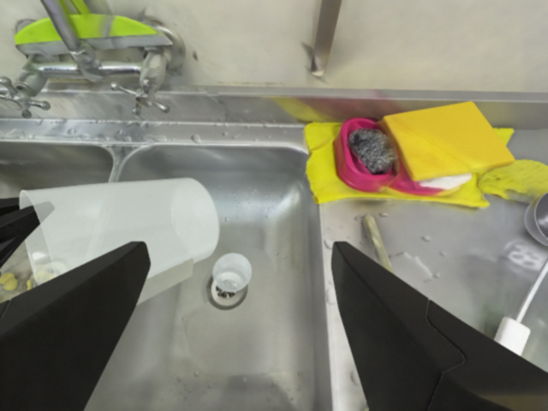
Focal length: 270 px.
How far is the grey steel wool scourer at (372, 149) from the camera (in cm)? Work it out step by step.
Real size ≈ 8.1 cm
Edges: (359, 128), (387, 171)
Apparent size = sqrt((387 - 359)^2 + (171 - 128)^2) = 51 px
Depth = focal length * real size / apparent size = 270 * 8.1 / 51 = 42.9 cm
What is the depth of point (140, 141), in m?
0.45
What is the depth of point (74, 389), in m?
0.06
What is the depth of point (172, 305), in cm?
48.5
